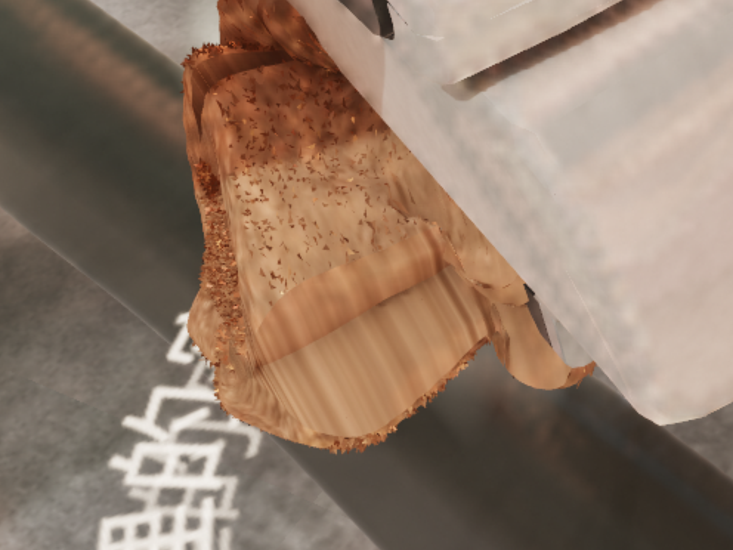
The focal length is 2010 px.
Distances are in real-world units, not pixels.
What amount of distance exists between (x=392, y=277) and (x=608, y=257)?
0.320 ft

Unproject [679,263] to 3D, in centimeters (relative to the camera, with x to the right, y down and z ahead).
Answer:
(4.3, -0.2, 27.3)

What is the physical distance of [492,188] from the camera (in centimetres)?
31.0

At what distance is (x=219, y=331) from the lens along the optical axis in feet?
1.21

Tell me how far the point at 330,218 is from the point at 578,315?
0.211ft

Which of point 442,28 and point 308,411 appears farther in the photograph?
point 308,411

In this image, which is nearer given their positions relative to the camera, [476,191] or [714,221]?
[714,221]

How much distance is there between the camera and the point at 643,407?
0.973 ft

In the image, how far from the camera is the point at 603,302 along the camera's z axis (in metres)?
0.27

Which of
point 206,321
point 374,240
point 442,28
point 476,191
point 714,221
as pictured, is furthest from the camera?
point 206,321

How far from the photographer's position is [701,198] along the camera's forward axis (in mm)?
270

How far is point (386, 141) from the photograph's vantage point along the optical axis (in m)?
0.36

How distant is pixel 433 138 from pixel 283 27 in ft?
0.18

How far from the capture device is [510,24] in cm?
24.6

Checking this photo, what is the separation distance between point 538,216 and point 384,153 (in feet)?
0.31

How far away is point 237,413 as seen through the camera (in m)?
0.38

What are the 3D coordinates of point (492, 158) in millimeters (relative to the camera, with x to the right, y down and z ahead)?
(19, -17, 302)

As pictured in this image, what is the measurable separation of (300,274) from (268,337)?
15mm

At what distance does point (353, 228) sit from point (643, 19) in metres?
0.10

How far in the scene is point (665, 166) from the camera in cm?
26.4

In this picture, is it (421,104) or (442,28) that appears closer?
(442,28)

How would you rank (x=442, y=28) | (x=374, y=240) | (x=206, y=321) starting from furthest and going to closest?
(x=206, y=321)
(x=374, y=240)
(x=442, y=28)

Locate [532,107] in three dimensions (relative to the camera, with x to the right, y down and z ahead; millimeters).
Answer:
(21, -22, 258)
